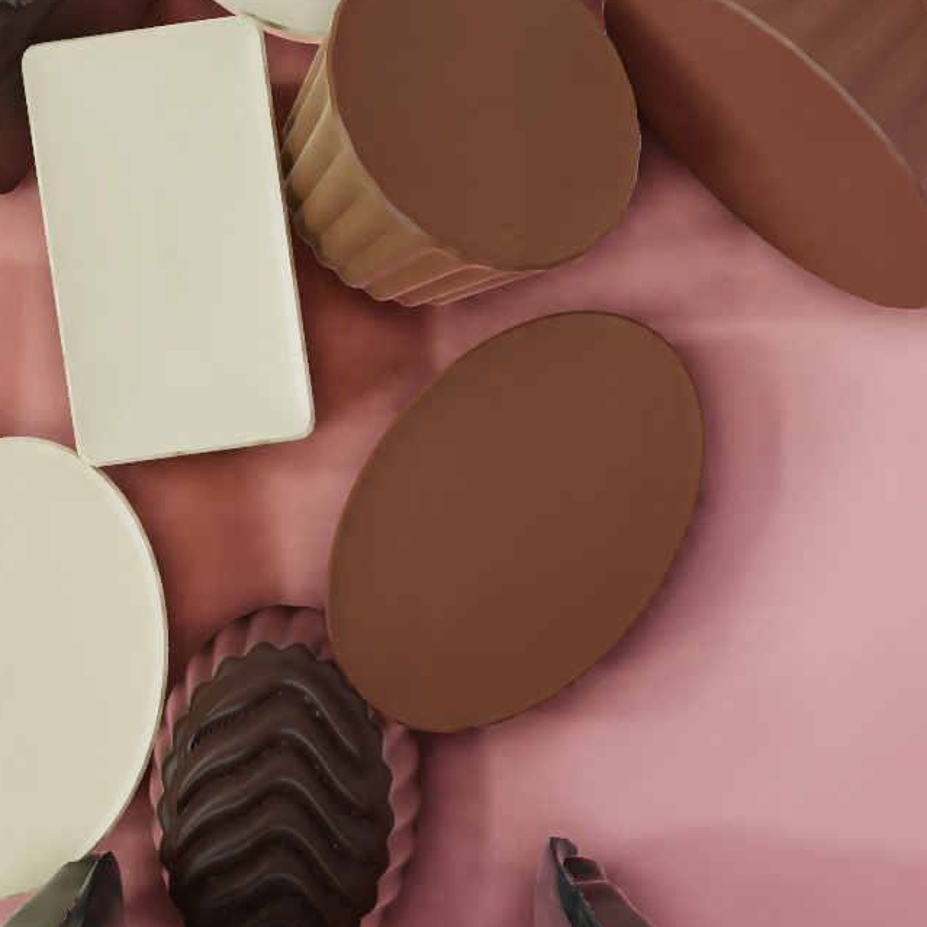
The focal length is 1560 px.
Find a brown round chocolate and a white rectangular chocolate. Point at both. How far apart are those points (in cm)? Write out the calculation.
Brown round chocolate: at (511, 90), depth: about 12.9 cm
White rectangular chocolate: at (164, 118), depth: about 13.4 cm
Difference across the image: about 2.9 cm
Depth difference = 13.4 - 12.9 = 0.5 cm
Distance = sqrt(difference across the image^2 + depth difference^2) = sqrt(2.9^2 + 0.5^2) = 2.9 cm
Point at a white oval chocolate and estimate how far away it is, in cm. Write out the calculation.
Location: (38, 678)
Opposite edges: (5, 438), (5, 899)
Apparent span = 899 - 438 = 461 px
True span: about 4.1 cm
Distance from the camera = focal length * true span / apparent span = 1560 * 4.1 / 461 = 13.9 cm
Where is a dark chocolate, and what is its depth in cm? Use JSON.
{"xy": [251, 737], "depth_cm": 13.7}
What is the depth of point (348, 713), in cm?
13.8
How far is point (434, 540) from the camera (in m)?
0.139
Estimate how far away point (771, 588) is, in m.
0.151
